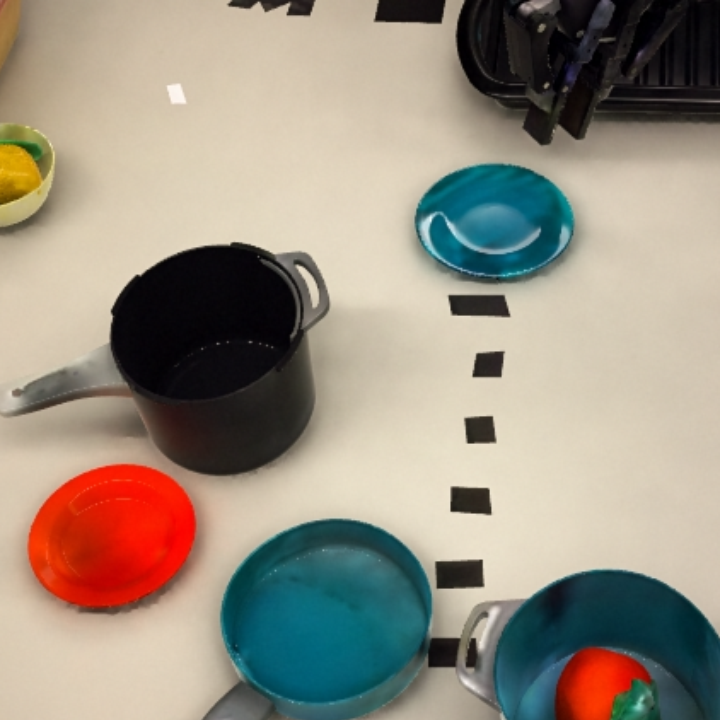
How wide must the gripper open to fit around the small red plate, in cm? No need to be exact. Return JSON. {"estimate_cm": 10}
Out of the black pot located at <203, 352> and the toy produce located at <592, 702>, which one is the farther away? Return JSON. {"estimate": "black pot"}
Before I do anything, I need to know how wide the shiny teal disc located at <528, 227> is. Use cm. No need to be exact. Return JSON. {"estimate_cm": 10}
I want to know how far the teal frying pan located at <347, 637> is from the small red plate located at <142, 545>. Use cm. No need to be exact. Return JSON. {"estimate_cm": 14}
